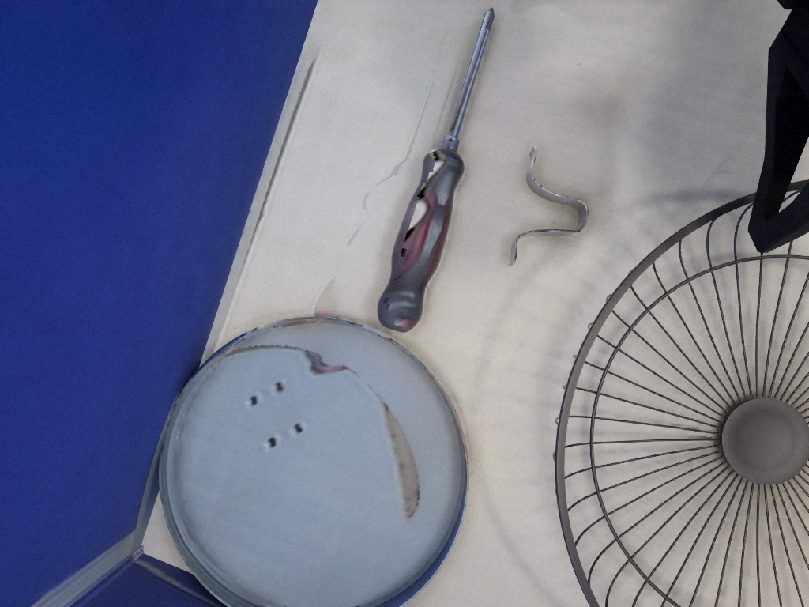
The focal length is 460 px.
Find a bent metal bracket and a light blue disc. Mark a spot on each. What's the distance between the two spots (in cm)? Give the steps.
Bent metal bracket: pixel (574, 204), depth ≈ 29.8 cm
Light blue disc: pixel (288, 503), depth ≈ 30.7 cm
Difference in the image plane ≈ 27.1 cm
Depth difference = 30.7 - 29.8 = 0.9 cm
Distance = √(difference in the image plane² + depth difference²) = √(27.1² + 0.9²) = 27.1 cm
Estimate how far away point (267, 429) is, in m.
0.309
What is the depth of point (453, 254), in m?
0.309
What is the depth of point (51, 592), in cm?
23.2
